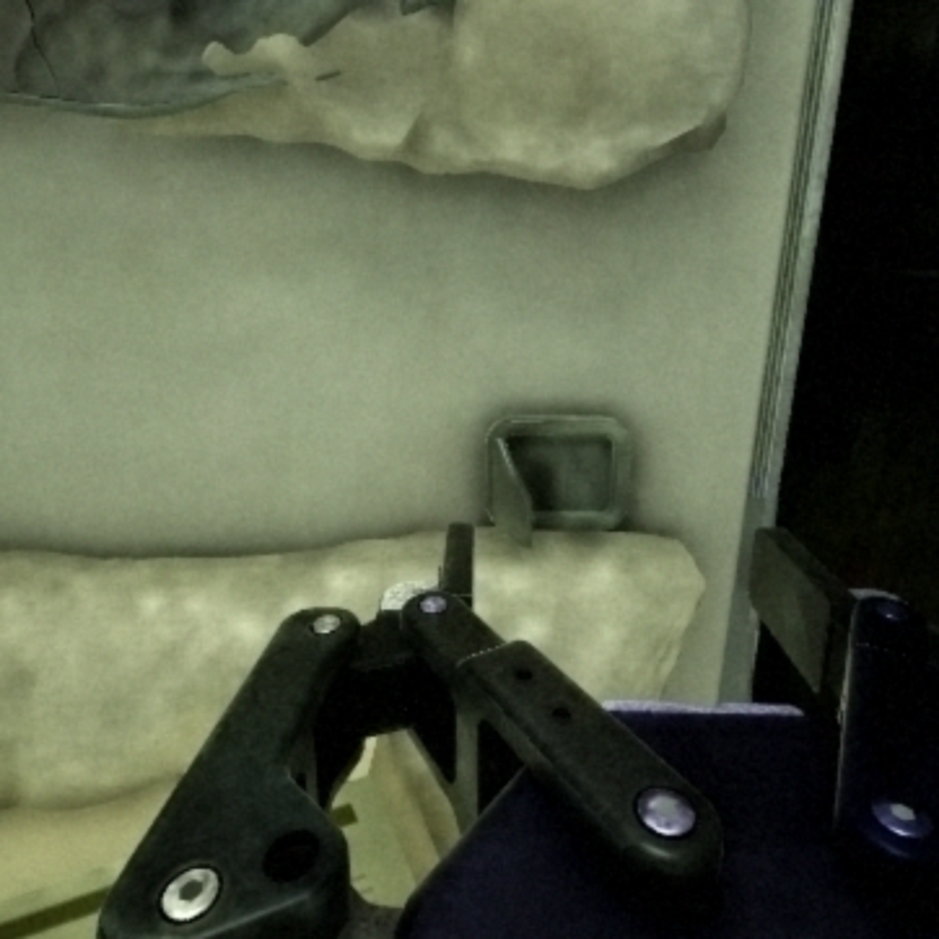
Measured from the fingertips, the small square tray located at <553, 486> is 6.5 cm away.
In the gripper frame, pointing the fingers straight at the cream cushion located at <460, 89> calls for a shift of 4.0 cm to the left and 11.8 cm up.
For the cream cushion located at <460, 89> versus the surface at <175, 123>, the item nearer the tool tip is the cream cushion located at <460, 89>.
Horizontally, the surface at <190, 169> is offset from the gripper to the left.
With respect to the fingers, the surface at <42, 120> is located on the left.
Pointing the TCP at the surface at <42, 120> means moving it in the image up.
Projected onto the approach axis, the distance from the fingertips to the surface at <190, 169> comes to 6.8 cm.
